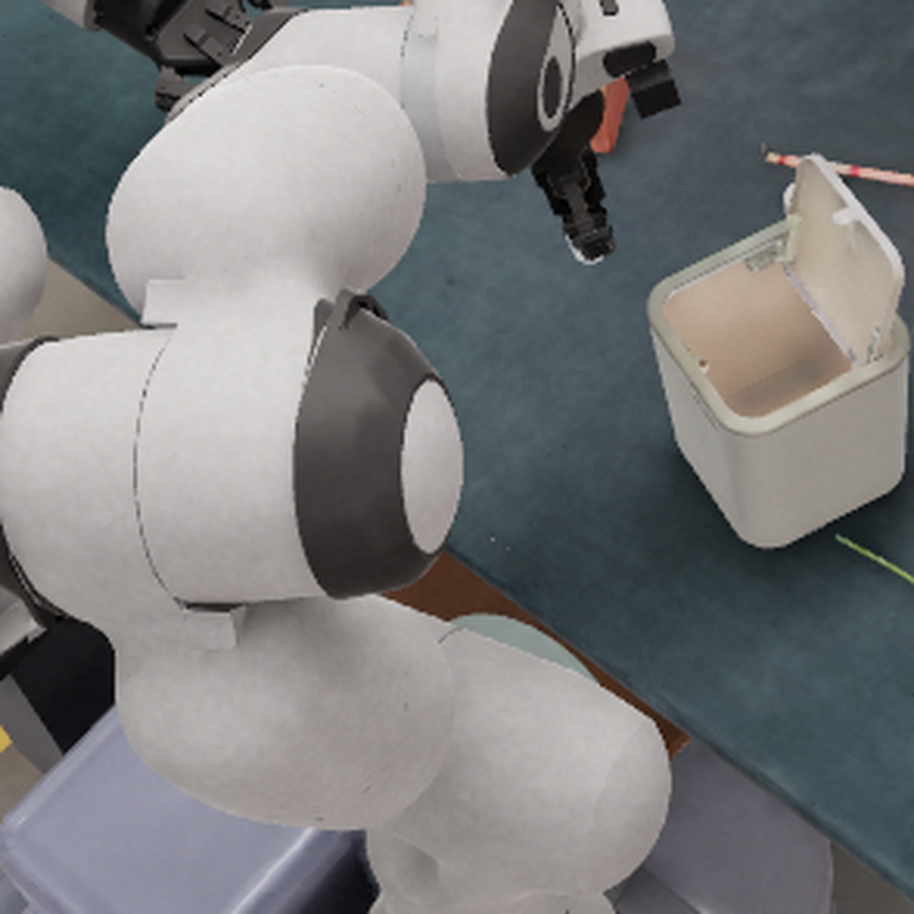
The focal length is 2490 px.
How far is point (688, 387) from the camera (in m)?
1.601
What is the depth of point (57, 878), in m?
1.640
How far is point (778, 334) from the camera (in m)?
1.735
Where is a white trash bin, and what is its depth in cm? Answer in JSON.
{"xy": [791, 374], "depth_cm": 175.7}
